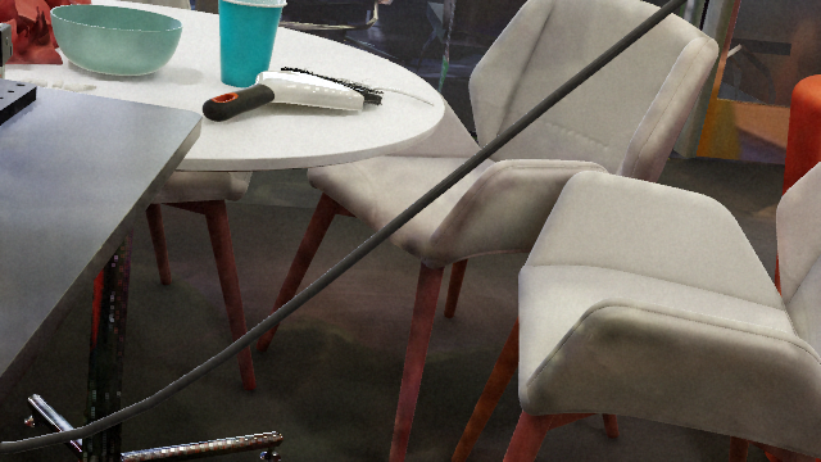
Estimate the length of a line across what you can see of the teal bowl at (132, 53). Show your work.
Real size ≈ 15.5 cm
Edges: (54, 34), (176, 46)
Size in pixels = sqrt((176 - 54)^2 + (46 - 34)^2) = 123 px
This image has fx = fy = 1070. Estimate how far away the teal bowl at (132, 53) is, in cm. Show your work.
Depth = focal length * real size / size in pixels = 1070 * 15.5 / 123 = 134.8 cm
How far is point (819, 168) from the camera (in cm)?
175.9
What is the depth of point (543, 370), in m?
1.399
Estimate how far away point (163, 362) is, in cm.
223.9
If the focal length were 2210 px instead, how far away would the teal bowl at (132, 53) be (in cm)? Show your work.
Depth = focal length * real size / size in pixels = 2210 * 15.5 / 123 = 278.5 cm
